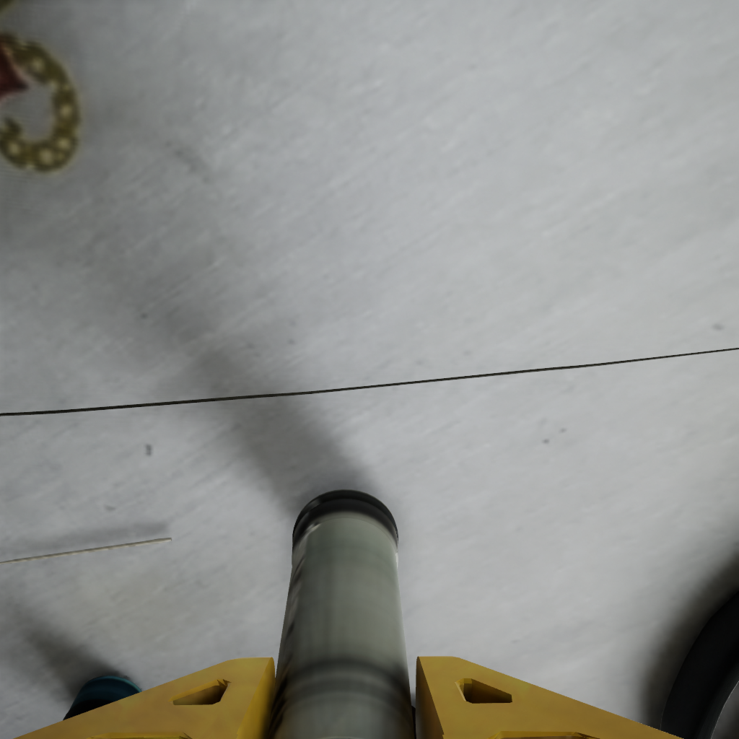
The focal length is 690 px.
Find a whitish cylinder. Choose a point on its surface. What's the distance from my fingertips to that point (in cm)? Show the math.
Where the fingertips would meet: pixel (342, 688), depth ≈ 9.1 cm
Whitish cylinder: pixel (333, 683), depth ≈ 8.2 cm
Ahead = object depth - fingertip depth = 8.2 - 9.1 = -0.9 cm
Right of the fingertips ≈ -0.1 cm
Down from the fingertips ≈ -0.5 cm
Total distance = √(ahead² + right² + down²) = √((-0.9)² + (-0.1)² + (-0.5)²) = 1.0 cm
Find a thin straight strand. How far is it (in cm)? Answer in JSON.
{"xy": [110, 548], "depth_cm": 13.4}
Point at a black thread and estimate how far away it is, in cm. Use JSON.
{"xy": [299, 392], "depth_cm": 9.3}
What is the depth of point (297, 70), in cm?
10.8
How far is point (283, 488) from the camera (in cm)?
13.3
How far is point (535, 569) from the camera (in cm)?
14.0
